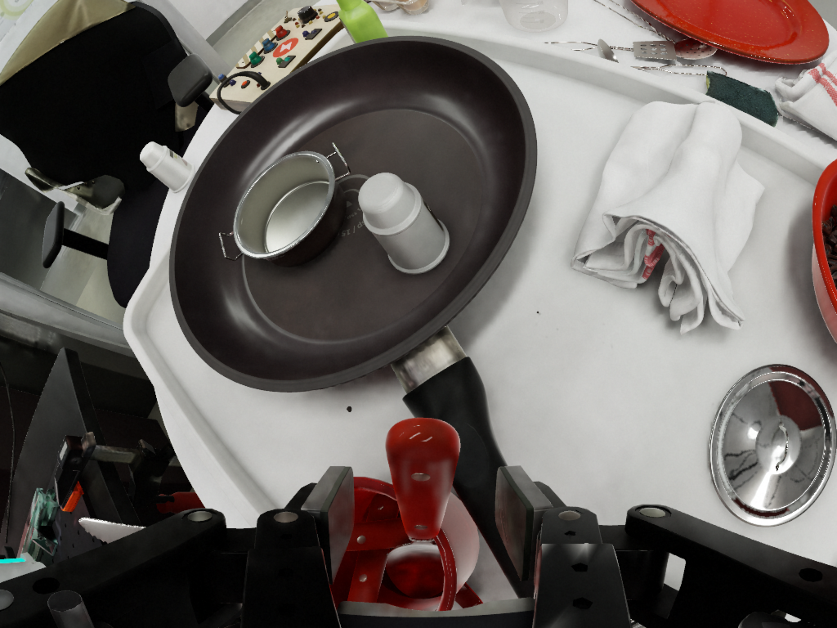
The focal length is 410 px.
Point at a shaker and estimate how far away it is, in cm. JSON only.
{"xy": [416, 240], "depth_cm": 25.2}
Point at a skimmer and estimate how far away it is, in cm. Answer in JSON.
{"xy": [703, 49], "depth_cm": 26.4}
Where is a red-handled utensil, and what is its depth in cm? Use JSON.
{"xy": [421, 509], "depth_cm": 12.0}
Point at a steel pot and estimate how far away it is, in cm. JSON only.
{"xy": [301, 205], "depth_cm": 34.3}
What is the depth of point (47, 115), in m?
0.721
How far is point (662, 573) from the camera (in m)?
0.065
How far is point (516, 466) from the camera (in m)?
0.117
